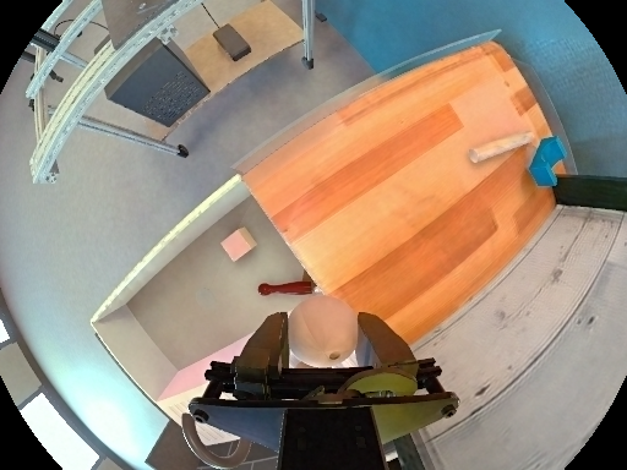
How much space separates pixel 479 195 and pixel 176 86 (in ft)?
2.025

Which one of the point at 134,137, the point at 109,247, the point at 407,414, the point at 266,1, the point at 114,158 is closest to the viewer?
the point at 407,414

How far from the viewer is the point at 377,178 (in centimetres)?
20.7

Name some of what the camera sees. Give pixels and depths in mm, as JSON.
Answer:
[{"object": "wooden ball", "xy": [330, 318], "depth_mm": 109}, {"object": "dark red bowling pin", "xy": [287, 288], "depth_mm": 299}, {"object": "light wooden rod", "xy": [527, 137], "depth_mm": 183}, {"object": "light wooden block", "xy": [239, 240], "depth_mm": 275}, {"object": "blue block", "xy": [543, 164], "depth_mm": 165}]

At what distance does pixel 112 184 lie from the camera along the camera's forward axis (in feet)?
2.379

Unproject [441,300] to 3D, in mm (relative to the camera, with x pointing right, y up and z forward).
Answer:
(139, -71, 224)

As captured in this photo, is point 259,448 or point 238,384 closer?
point 238,384

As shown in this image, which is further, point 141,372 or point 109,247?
point 109,247

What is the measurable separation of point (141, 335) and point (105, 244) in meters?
0.767

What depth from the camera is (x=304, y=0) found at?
0.343 meters

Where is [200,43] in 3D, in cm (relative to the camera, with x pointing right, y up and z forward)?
(-35.0, 59.2, 50.1)

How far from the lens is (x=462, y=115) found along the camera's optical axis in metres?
0.197

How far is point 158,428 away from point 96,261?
1151mm

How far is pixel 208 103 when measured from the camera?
692 mm

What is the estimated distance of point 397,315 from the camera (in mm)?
225

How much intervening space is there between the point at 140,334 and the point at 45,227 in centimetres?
136.7

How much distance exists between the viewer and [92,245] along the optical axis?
29.95 inches

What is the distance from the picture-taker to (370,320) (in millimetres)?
115
